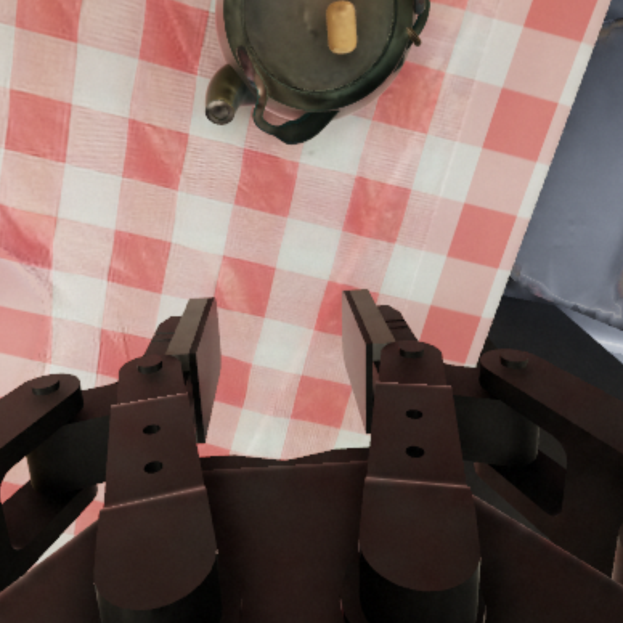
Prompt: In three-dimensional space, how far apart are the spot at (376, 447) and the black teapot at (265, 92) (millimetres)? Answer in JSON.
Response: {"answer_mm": 182}

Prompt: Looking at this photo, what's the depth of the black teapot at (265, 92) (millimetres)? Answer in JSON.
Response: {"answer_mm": 223}

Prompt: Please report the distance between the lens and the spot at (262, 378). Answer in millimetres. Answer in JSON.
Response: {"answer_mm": 343}

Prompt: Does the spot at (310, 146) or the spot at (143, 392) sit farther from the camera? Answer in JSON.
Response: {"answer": "spot at (310, 146)"}

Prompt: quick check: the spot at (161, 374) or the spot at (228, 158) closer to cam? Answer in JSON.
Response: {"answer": "spot at (161, 374)"}

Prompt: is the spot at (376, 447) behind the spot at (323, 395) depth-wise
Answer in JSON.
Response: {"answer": false}

